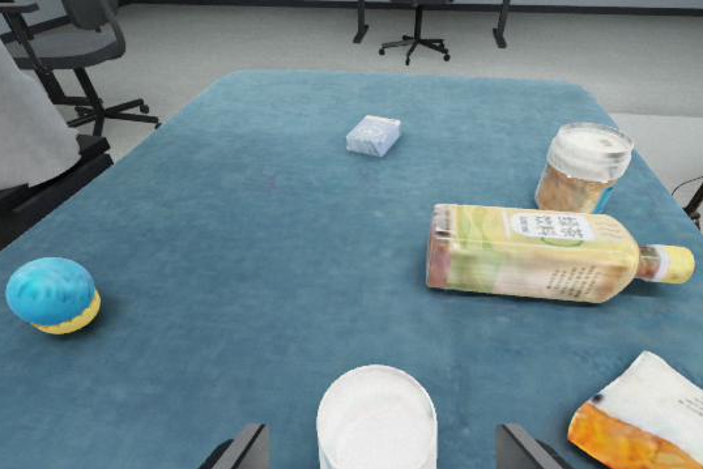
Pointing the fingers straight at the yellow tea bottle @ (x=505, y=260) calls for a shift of 10.1 centimetres to the right and 7.0 centimetres up.
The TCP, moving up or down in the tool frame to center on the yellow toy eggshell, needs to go 2.0 centimetres up.
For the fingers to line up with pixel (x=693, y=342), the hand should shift 24.5 centimetres to the right.
